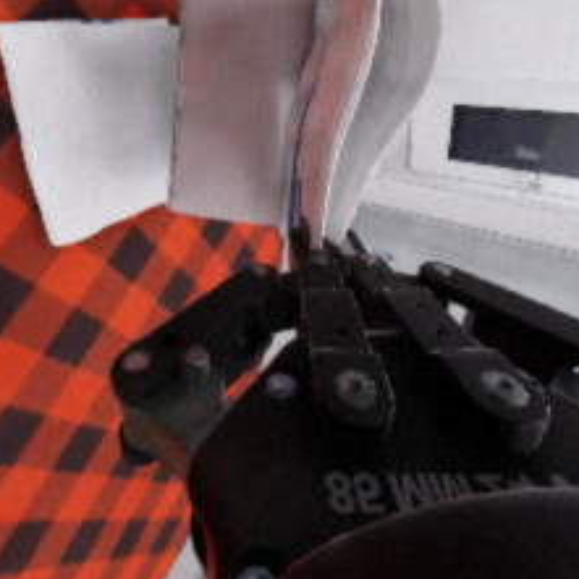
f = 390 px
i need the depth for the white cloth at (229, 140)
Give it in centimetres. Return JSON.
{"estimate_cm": 20.1}
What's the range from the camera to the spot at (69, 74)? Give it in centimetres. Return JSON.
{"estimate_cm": 19.8}
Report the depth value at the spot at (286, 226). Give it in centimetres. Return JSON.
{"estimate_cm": 21.3}
